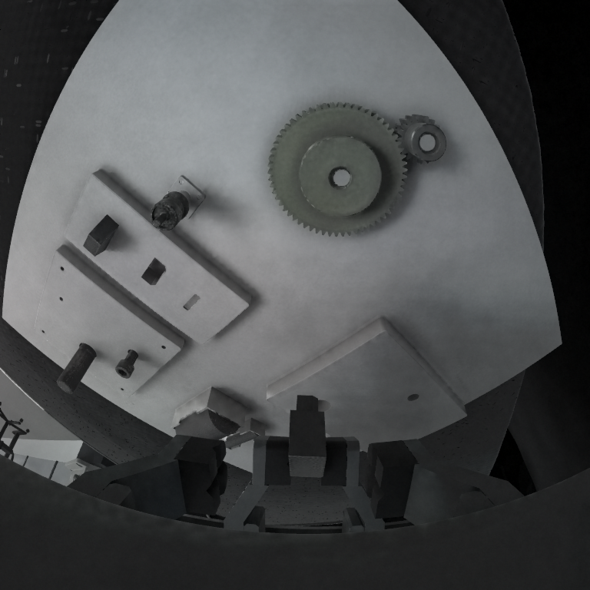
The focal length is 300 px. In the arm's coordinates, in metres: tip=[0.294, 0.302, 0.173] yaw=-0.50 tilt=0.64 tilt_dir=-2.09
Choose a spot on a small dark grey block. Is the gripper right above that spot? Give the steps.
Small dark grey block: pixel (101, 238)
Going straight down, the gripper lands at: (303, 275)
Gap right in the picture ≈ -0.103 m
Gap up in the picture ≈ 0.035 m
Picture right, in the arm's axes = (cos(yaw), sin(yaw)) = (cos(-0.50), sin(-0.50)) = (0.878, -0.479)
Picture up, in the arm's axes = (-sin(yaw), cos(yaw)) = (0.479, 0.878)
Move = gap right × picture right + gap up × picture up = -0.103 × (0.878, -0.479) + 0.035 × (0.479, 0.878) = (-0.074, 0.080) m
Target = tip + move = (0.294, 0.302) + (-0.074, 0.080) = (0.220, 0.382) m
Length of the move = √((-0.074)² + 0.080²) = 0.109 m
Lined up (within 0.02 m)? 0.109 ≥ 0.02, so no
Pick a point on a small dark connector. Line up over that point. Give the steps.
Small dark connector: pixel (171, 209)
Going straight down, the gripper lands at: (303, 275)
Gap right in the picture ≈ -0.055 m
Gap up in the picture ≈ 0.049 m
Picture right, in the arm's axes = (cos(yaw), sin(yaw)) = (cos(-0.50), sin(-0.50)) = (0.878, -0.479)
Picture up, in the arm's axes = (-sin(yaw), cos(yaw)) = (0.479, 0.878)
Move = gap right × picture right + gap up × picture up = -0.055 × (0.878, -0.479) + 0.049 × (0.479, 0.878) = (-0.025, 0.069) m
Target = tip + move = (0.294, 0.302) + (-0.025, 0.069) = (0.269, 0.371) m
Length of the move = √((-0.025)² + 0.069²) = 0.073 m
Lined up already (within 0.02 m)? 0.073 ≥ 0.02, so no
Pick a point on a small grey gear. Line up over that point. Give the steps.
Small grey gear: pixel (407, 136)
Going straight down, the gripper lands at: (303, 275)
Gap right in the picture ≈ 0.042 m
Gap up in the picture ≈ 0.079 m
Picture right, in the arm's axes = (cos(yaw), sin(yaw)) = (cos(-0.50), sin(-0.50)) = (0.878, -0.479)
Picture up, in the arm's axes = (-sin(yaw), cos(yaw)) = (0.479, 0.878)
Move = gap right × picture right + gap up × picture up = 0.042 × (0.878, -0.479) + 0.079 × (0.479, 0.878) = (0.075, 0.049) m
Target = tip + move = (0.294, 0.302) + (0.075, 0.049) = (0.369, 0.351) m
Length of the move = √(0.075² + 0.049²) = 0.090 m
Lined up already (within 0.02 m)? 0.090 ≥ 0.02, so no
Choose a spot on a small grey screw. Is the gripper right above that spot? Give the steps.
Small grey screw: pixel (127, 363)
Going straight down, the gripper lands at: (303, 275)
Gap right in the picture ≈ -0.122 m
Gap up in the picture ≈ -0.060 m
Picture right, in the arm's axes = (cos(yaw), sin(yaw)) = (cos(-0.50), sin(-0.50)) = (0.878, -0.479)
Picture up, in the arm's axes = (-sin(yaw), cos(yaw)) = (0.479, 0.878)
Move = gap right × picture right + gap up × picture up = -0.122 × (0.878, -0.479) + (-0.060) × (0.479, 0.878) = (-0.136, 0.006) m
Target = tip + move = (0.294, 0.302) + (-0.136, 0.006) = (0.158, 0.308) m
Length of the move = √((-0.136)² + 0.006²) = 0.136 m
Lined up (within 0.02 m)? 0.136 ≥ 0.02, so no
